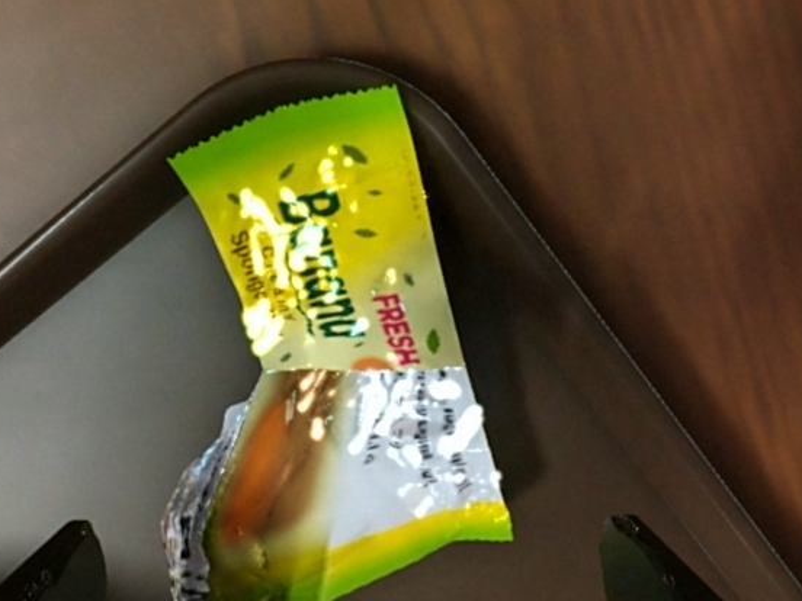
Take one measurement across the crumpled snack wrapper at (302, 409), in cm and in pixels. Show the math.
Physical size ≈ 12.9 cm
Edge pixels: (230, 130), (349, 591)
Apparent size = sqrt((349 - 230)^2 + (591 - 130)^2) = 476 px
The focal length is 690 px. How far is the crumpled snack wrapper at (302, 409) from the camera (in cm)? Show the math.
Distance from the camera = focal length * physical size / apparent size = 690 * 12.9 / 476 = 18.7 cm
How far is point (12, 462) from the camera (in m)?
0.200
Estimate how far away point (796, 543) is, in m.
0.208
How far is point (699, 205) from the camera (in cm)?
18.4
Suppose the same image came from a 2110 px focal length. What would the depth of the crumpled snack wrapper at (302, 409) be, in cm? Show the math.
Distance from the camera = focal length * physical size / apparent size = 2110 * 12.9 / 476 = 57.2 cm
